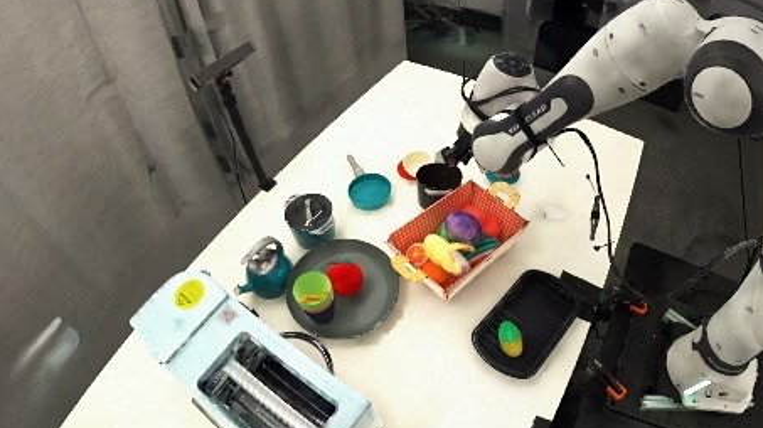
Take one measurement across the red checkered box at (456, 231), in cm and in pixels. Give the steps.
Physical size ≈ 18.5 cm
Edges: (433, 204), (486, 266)
Size in the image = √((486 - 433)² + (266 - 204)²) = 82 px
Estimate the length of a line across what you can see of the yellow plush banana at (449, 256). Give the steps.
Physical size ≈ 9.6 cm
Edges: (424, 248), (467, 262)
Size in the image = √((467 - 424)² + (262 - 248)²) = 45 px
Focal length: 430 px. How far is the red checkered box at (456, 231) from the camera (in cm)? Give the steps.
Distance = focal length · physical size / size in the image = 430 · 18.5 / 82 = 97.0 cm
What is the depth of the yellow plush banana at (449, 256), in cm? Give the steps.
Distance = focal length · physical size / size in the image = 430 · 9.6 / 45 = 91.7 cm
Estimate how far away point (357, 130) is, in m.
1.274
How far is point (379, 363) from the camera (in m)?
0.830
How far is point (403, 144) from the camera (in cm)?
123.3
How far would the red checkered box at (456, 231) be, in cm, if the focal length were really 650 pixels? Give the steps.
Distance = focal length · physical size / size in the image = 650 · 18.5 / 82 = 146.6 cm
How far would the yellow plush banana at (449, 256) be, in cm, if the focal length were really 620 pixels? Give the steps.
Distance = focal length · physical size / size in the image = 620 · 9.6 / 45 = 132.3 cm
